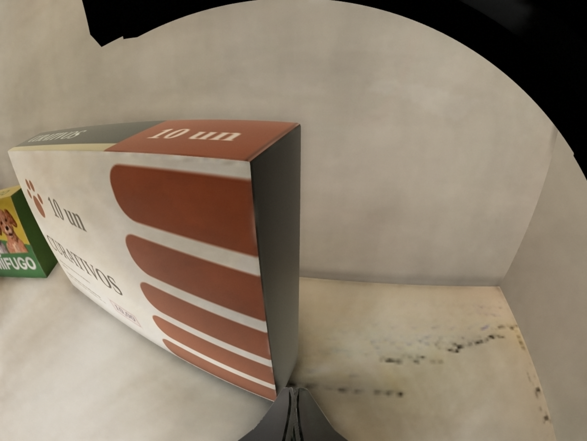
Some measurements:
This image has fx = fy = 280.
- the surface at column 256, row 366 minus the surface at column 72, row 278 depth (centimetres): -5
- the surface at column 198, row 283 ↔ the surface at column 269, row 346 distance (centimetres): 2
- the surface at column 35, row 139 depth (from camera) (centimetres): 8
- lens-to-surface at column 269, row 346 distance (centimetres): 6
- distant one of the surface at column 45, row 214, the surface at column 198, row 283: surface at column 45, row 214
